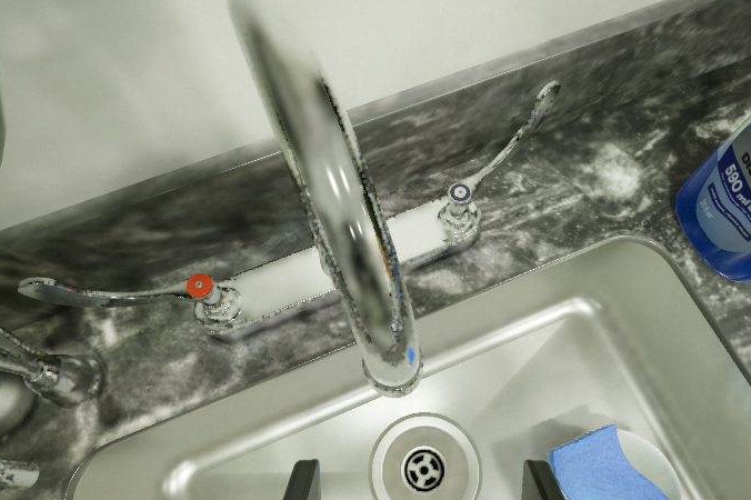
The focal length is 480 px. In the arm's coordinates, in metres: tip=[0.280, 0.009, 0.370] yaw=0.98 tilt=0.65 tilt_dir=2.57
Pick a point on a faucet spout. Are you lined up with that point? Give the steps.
Faucet spout: at (272, 47)
Spot straight below the gripper: (414, 470)
Gap right in the image ≈ -0.035 m
Gap up in the image ≈ 0.097 m
Image right, in the arm's axes = (cos(yaw), sin(yaw)) = (cos(0.98), sin(0.98)) = (0.557, 0.830)
Image up, in the arm's axes = (-sin(yaw), cos(yaw)) = (-0.830, 0.557)
Move = gap right × image right + gap up × image up = -0.035 × (0.557, 0.830) + 0.097 × (-0.830, 0.557) = (-0.100, 0.025) m
Target = tip + move = (0.280, 0.009) + (-0.100, 0.025) = (0.180, 0.034) m
Distance to move = √((-0.100)² + 0.025²) = 0.103 m
Lined up (within 0.02 m)? 0.103 ≥ 0.02, so no
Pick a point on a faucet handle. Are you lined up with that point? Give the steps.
Faucet handle: at (199, 287)
Spot straight below the gripper: (414, 470)
Gap right in the image ≈ -0.153 m
Gap up in the image ≈ 0.124 m
Image right, in the arm's axes = (cos(yaw), sin(yaw)) = (cos(0.98), sin(0.98)) = (0.557, 0.830)
Image up, in the arm's axes = (-sin(yaw), cos(yaw)) = (-0.830, 0.557)
Move = gap right × image right + gap up × image up = -0.153 × (0.557, 0.830) + 0.124 × (-0.830, 0.557) = (-0.188, -0.058) m
Target = tip + move = (0.280, 0.009) + (-0.188, -0.058) = (0.092, -0.049) m
Distance to move = √((-0.188)² + (-0.058)²) = 0.197 m
Lined up (within 0.02 m)? 0.197 ≥ 0.02, so no
